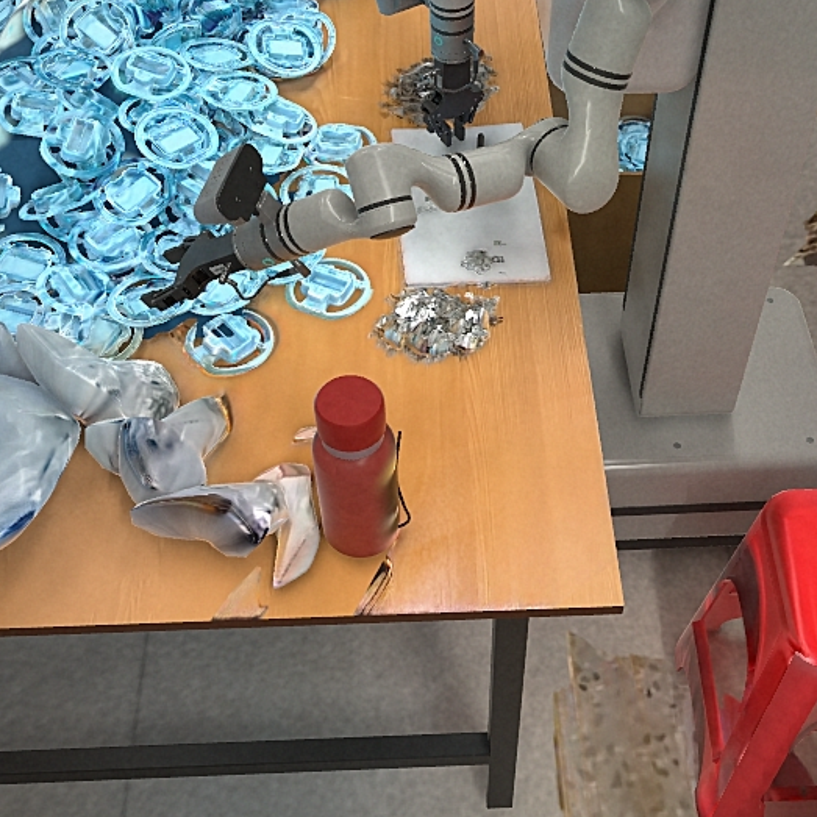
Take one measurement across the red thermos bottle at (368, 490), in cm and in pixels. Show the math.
True size ≈ 8.3 cm
Endpoints: (318, 497), (399, 486)
Size in the image = √((399 - 318)² + (497 - 486)²) = 82 px
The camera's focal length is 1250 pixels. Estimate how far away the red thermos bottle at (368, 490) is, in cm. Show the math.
Depth = focal length · true size / size in the image = 1250 · 8.3 / 82 = 126.5 cm
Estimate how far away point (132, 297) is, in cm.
154.8
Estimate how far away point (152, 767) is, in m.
1.74
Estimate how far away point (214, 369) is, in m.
1.50
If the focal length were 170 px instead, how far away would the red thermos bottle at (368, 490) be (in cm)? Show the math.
Depth = focal length · true size / size in the image = 170 · 8.3 / 82 = 17.2 cm
